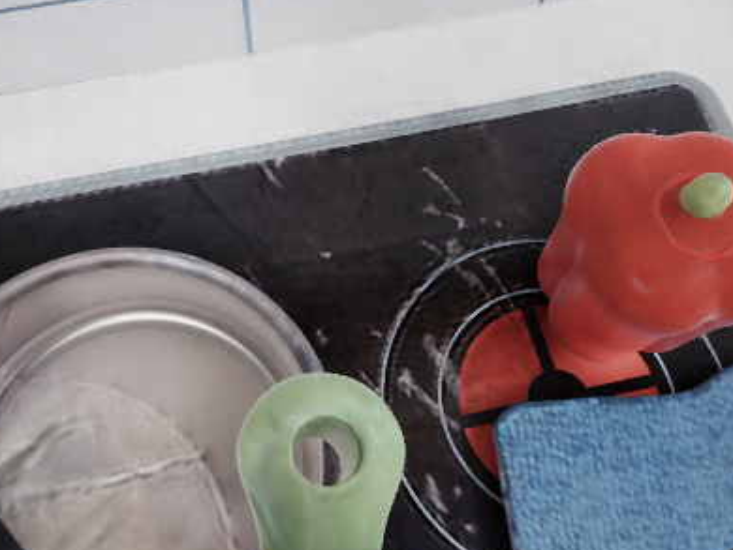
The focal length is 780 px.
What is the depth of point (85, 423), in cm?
19.8
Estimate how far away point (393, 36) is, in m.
0.256
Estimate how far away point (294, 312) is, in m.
0.211
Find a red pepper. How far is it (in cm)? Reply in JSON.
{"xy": [675, 271], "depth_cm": 15.6}
